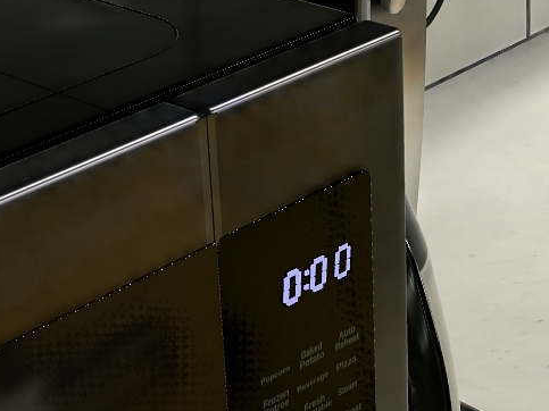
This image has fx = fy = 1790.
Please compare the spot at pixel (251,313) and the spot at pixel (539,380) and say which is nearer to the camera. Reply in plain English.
The nearer one is the spot at pixel (251,313).

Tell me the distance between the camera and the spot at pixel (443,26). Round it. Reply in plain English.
Close to 147 cm.

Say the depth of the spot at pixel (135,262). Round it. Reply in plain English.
It's roughly 58 cm from the lens.

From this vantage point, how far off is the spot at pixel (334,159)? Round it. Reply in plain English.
The camera is 64 cm from the spot at pixel (334,159).

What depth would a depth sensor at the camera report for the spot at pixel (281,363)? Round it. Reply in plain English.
About 64 cm.

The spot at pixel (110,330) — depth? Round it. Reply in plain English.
58 cm, roughly.

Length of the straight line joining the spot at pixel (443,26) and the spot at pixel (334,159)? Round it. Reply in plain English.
Around 85 cm.

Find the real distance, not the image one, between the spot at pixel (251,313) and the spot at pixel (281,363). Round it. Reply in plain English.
Just about 3 cm.

